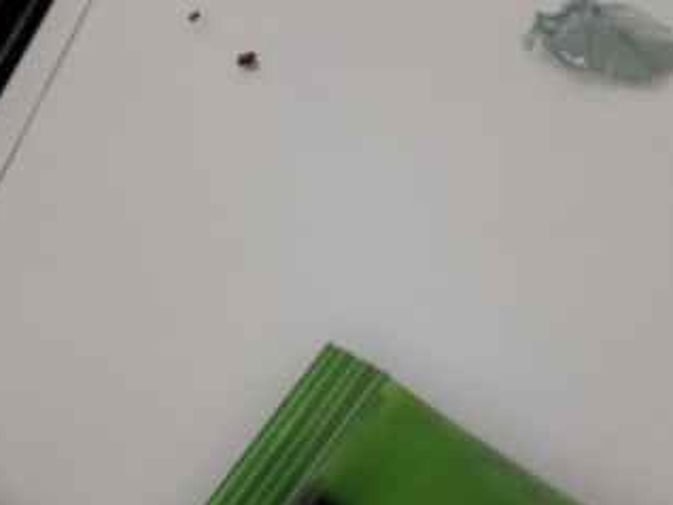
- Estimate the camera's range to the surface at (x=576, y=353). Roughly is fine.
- 10 centimeters.
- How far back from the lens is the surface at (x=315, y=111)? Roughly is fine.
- 15 centimeters.
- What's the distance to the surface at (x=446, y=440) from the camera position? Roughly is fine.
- 8 centimeters.
